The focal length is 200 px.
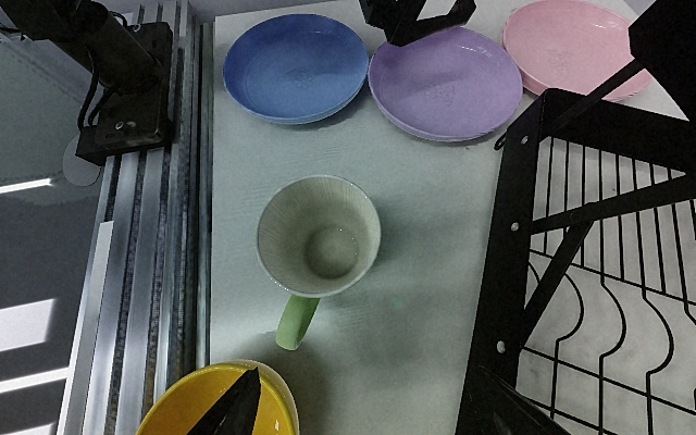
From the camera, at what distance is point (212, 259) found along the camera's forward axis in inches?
8.89

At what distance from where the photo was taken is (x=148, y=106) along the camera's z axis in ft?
0.815

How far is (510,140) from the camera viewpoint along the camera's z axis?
227 mm

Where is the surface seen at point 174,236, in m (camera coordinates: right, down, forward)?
(-0.190, 0.021, 0.221)

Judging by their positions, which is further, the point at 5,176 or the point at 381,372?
the point at 5,176

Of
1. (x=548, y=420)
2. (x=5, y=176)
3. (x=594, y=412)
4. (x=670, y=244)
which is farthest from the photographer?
(x=5, y=176)

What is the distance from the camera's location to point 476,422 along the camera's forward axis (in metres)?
0.142

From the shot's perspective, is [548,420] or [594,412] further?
[594,412]

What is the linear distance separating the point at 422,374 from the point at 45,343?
37.8cm

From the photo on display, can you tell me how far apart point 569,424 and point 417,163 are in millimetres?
286

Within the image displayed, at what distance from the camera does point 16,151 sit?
27.4 cm

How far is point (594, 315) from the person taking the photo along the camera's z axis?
204mm

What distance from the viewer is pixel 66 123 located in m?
0.287

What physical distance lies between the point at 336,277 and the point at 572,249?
0.179 meters

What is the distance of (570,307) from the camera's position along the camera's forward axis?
20.6 cm

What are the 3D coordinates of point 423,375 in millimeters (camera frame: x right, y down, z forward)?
(71, 149, 191)

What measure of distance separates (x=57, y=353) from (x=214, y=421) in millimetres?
295
